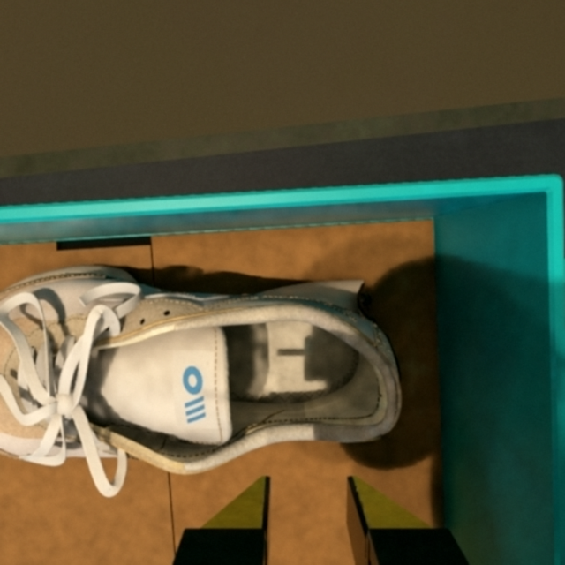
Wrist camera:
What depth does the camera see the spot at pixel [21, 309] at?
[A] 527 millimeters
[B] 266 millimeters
[B] 266 millimeters
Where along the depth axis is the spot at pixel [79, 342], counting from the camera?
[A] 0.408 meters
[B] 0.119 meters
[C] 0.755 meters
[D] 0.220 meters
[D] 0.220 meters
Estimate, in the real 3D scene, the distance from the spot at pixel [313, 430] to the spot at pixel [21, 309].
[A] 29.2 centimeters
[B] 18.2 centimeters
[B] 18.2 centimeters
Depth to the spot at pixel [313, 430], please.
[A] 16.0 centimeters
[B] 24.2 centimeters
[B] 24.2 centimeters
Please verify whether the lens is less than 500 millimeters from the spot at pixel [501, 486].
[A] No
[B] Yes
[B] Yes
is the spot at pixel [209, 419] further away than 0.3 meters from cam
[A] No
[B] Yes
[A] No
